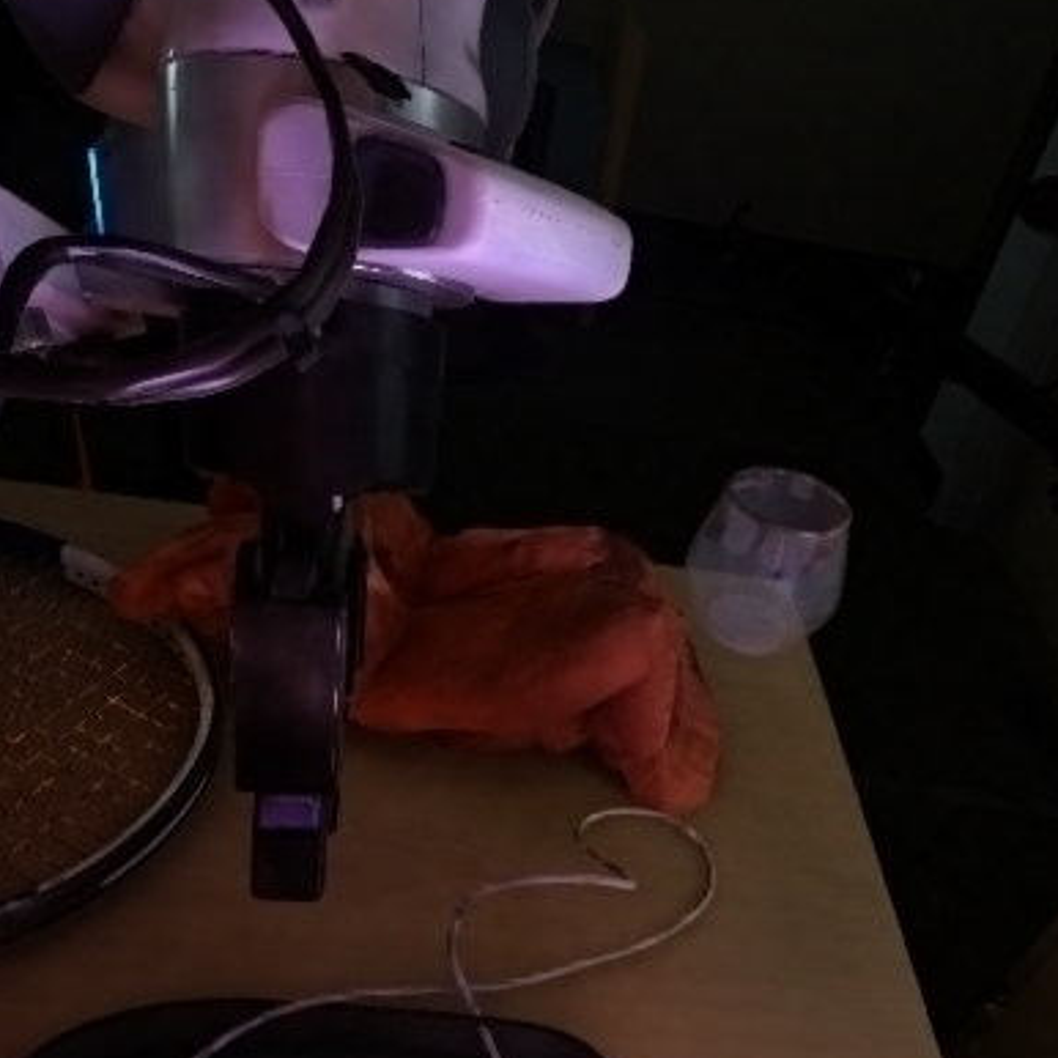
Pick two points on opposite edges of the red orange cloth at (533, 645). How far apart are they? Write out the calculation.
Real size ~ 12.6 cm
Edge pixels: (503, 750), (568, 526)
Size in pixels = sqrt((568 - 503)**2 + (750 - 526)**2) = 233 px
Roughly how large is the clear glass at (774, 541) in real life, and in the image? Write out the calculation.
Real size ~ 12.2 cm
Edge pixels: (737, 654), (798, 472)
Size in pixels = sqrt((798 - 737)**2 + (654 - 472)**2) = 192 px
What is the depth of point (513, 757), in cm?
54.8
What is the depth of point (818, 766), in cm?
58.5
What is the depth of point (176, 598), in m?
0.522
